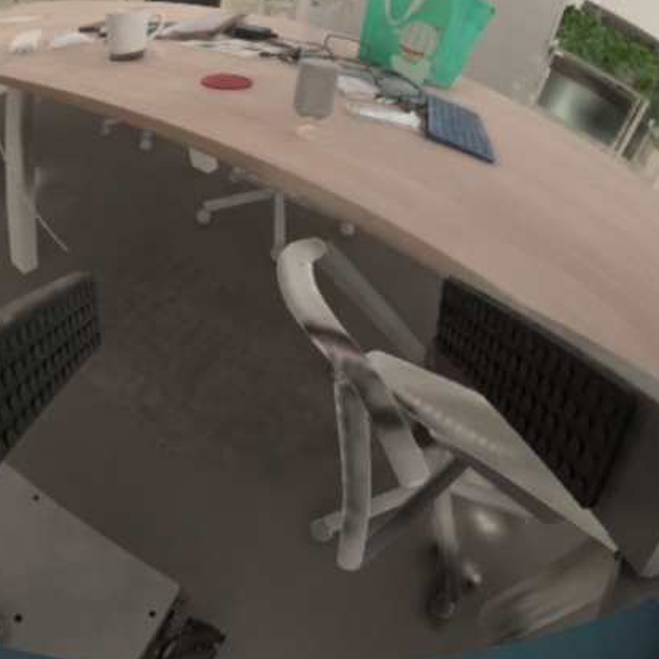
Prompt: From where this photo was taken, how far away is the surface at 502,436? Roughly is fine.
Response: About 0.45 m.

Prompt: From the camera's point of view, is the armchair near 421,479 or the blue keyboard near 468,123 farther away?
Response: The blue keyboard.

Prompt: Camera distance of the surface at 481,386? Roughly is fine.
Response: About 0.09 m.

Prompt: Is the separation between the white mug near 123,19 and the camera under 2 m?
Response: Yes.

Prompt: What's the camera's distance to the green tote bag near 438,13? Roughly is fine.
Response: About 0.78 m.

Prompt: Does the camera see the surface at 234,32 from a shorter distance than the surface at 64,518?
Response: No.

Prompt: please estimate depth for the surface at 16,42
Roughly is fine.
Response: About 0.78 m.

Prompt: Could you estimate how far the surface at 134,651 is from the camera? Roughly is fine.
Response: About 0.44 m.

